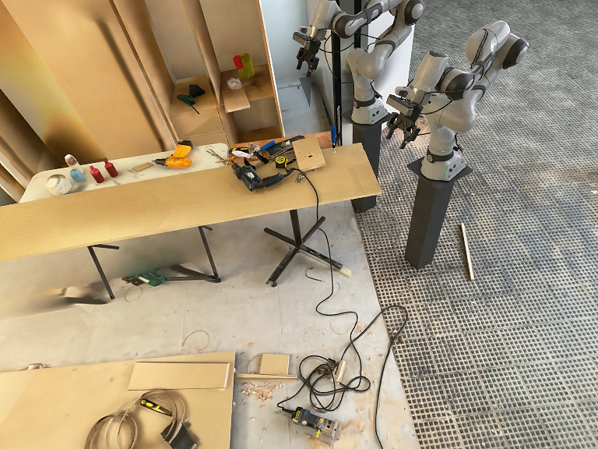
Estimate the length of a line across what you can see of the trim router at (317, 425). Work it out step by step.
Real span ≈ 23.6 cm
Edge pixels: (291, 416), (335, 431)
Span in the image = √((335 - 291)² + (431 - 416)²) = 46 px
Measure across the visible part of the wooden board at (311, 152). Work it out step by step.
Real span ≈ 14.2 cm
Edge pixels: (296, 157), (320, 150)
Span in the image = √((320 - 296)² + (157 - 150)²) = 25 px
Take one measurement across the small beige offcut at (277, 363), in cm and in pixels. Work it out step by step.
Real span ≈ 16.0 cm
Edge pixels: (261, 363), (288, 364)
Span in the image = √((288 - 261)² + (364 - 363)²) = 27 px
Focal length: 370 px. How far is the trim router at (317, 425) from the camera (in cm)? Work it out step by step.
Distance = focal length · real span / span in the image = 370 · 23.6 / 46 = 189.8 cm
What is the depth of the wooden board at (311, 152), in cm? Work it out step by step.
Distance = focal length · real span / span in the image = 370 · 14.2 / 25 = 210.2 cm
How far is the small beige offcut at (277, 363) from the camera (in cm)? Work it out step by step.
Distance = focal length · real span / span in the image = 370 · 16.0 / 27 = 219.3 cm
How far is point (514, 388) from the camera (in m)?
2.001
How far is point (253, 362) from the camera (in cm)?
221.6
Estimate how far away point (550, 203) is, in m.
2.817
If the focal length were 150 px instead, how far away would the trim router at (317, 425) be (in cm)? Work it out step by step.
Distance = focal length · real span / span in the image = 150 · 23.6 / 46 = 77.0 cm
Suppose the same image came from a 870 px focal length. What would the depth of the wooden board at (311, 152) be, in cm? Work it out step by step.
Distance = focal length · real span / span in the image = 870 · 14.2 / 25 = 494.2 cm
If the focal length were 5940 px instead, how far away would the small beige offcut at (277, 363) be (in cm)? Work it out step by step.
Distance = focal length · real span / span in the image = 5940 · 16.0 / 27 = 3520.0 cm
